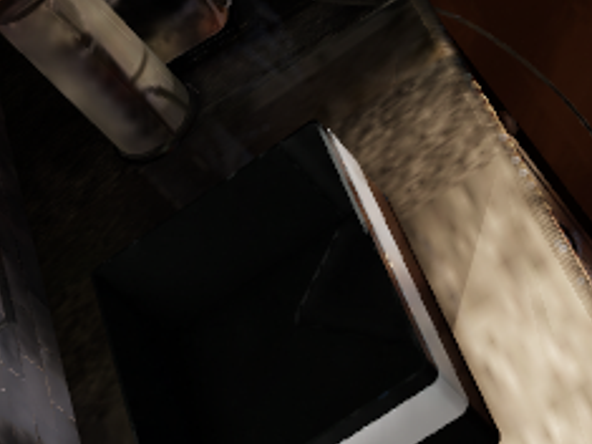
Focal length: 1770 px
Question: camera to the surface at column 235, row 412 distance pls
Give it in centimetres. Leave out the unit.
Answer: 198

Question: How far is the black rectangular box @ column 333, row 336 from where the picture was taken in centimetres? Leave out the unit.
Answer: 196

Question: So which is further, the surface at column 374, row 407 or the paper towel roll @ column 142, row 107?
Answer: paper towel roll @ column 142, row 107

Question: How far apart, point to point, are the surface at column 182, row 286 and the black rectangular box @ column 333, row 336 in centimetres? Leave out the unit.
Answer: 21

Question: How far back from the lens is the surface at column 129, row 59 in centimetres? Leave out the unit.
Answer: 224

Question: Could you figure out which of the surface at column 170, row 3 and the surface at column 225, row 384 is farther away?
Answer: surface at column 170, row 3

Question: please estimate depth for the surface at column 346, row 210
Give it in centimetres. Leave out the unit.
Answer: 205

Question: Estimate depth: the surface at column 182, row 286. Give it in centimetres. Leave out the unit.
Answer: 206

